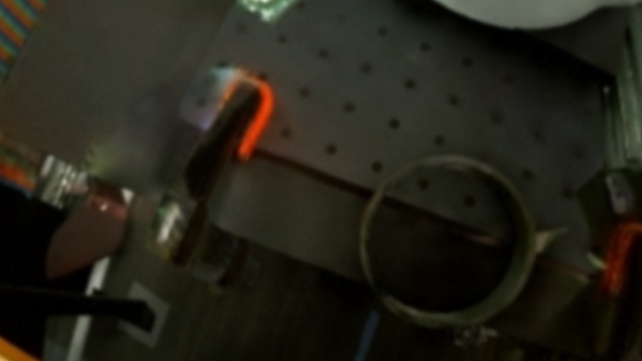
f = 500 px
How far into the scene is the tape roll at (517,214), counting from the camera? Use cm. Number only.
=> 23.7
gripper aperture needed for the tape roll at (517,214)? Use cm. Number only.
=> 8.3
